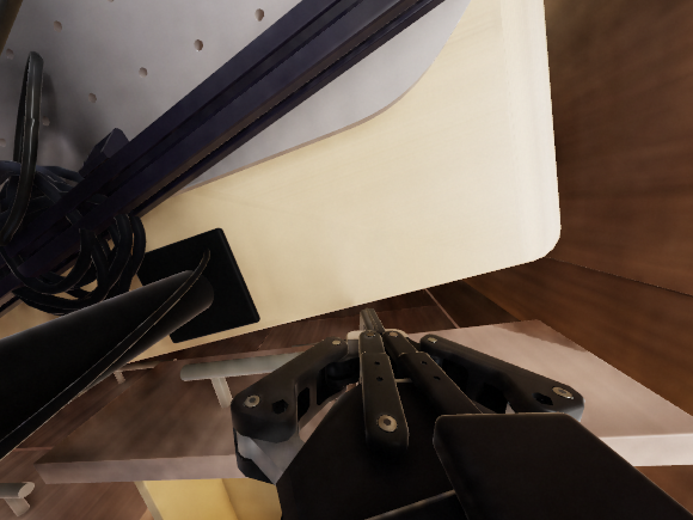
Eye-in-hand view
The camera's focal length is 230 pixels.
> What is the depth value of the surface at (658,459) (millimeters)? Don't use digits.
one hundred nineteen millimetres
> Tell me the distance from the viewpoint to the surface at (176,494). Give it in millimeters. Don't use digits.
one hundred ninety-eight millimetres
> In terms of distance from the camera, does the surface at (478,488) exceed the surface at (477,23)? Answer yes or no.
no
> For this image, determine the depth of the surface at (372,264). Give it in millimeters. Don't use digits.
one hundred seventy-three millimetres
